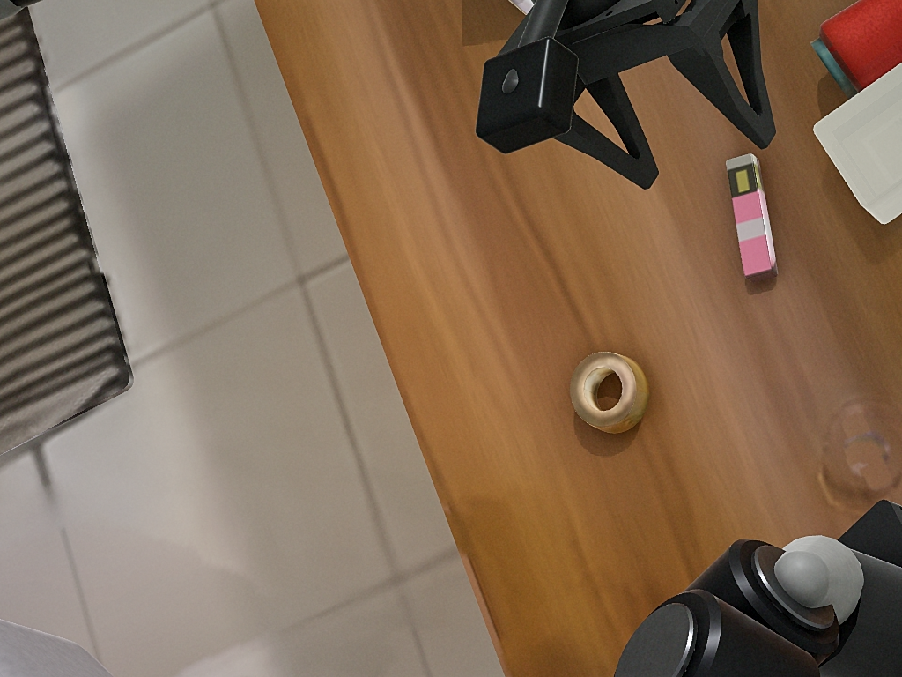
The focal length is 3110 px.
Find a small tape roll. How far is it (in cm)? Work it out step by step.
Pixel: (582, 390)
Edges: (570, 379), (647, 404)
Size in the image = sqrt((647 - 570)^2 + (404 - 379)^2) = 81 px
Real size: about 4.7 cm
Distance = focal length * real size / size in the image = 3110 * 4.7 / 81 = 180.5 cm
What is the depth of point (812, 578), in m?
1.213
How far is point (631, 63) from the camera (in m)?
1.441
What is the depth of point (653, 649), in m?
1.173
